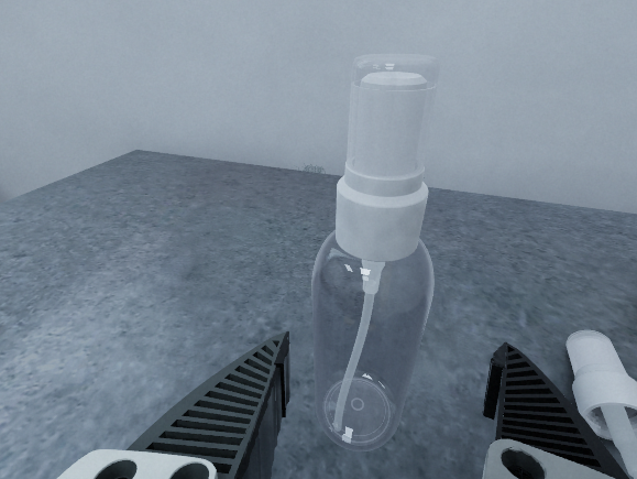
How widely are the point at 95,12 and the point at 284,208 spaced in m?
0.319

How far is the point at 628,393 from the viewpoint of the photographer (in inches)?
4.81

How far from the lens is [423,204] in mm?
77

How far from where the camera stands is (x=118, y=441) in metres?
0.133

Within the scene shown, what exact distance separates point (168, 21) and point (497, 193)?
0.384 metres

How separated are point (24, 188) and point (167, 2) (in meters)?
0.491

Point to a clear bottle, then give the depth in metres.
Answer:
(359,388), 0.100 metres

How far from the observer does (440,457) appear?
0.126m

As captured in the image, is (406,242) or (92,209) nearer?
(406,242)

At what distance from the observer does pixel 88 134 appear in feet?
1.549

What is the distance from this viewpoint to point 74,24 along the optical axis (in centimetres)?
38.6

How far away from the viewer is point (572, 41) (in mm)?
247

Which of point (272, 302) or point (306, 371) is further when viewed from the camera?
point (272, 302)

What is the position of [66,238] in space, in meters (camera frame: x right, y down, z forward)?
(-0.205, 0.000, 0.264)

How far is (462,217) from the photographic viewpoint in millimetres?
287

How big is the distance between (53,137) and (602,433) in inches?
26.88

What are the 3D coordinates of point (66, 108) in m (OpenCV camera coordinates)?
(-0.353, -0.183, 0.460)

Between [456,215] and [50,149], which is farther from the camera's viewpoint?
[50,149]
